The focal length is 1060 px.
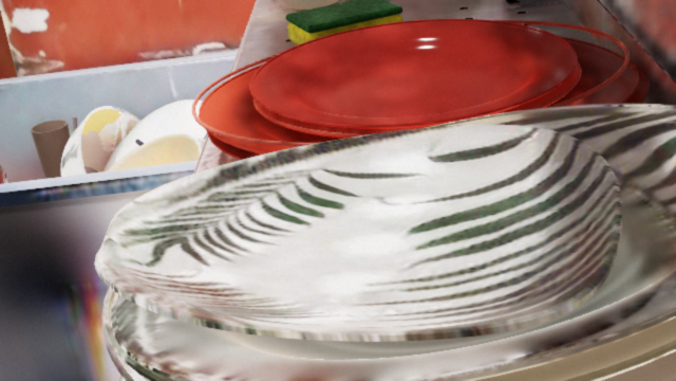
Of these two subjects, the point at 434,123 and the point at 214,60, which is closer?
the point at 434,123

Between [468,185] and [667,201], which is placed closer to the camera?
[667,201]

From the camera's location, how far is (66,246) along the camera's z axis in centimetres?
108.2

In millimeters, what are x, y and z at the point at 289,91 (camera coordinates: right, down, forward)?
(-28, -57, 616)

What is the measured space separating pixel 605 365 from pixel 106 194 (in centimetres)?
81.4

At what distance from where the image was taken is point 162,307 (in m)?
0.34

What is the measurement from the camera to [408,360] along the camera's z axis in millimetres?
284

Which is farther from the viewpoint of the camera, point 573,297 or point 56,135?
point 56,135

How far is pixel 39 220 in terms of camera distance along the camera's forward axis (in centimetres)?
106.8

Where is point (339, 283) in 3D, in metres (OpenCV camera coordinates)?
(0.001, 0.032, 0.363)

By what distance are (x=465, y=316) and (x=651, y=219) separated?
99mm

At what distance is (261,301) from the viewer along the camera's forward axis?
352mm

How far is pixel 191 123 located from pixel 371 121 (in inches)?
32.79

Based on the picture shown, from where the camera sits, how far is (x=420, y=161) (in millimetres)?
459

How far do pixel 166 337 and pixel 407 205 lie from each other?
0.420ft

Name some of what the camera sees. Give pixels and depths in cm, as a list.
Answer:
- red plate (488, 66): 65.0 cm
- striped dish (279, 221): 42.1 cm

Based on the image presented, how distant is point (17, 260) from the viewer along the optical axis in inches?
42.92

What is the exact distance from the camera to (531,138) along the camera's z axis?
45.3 centimetres
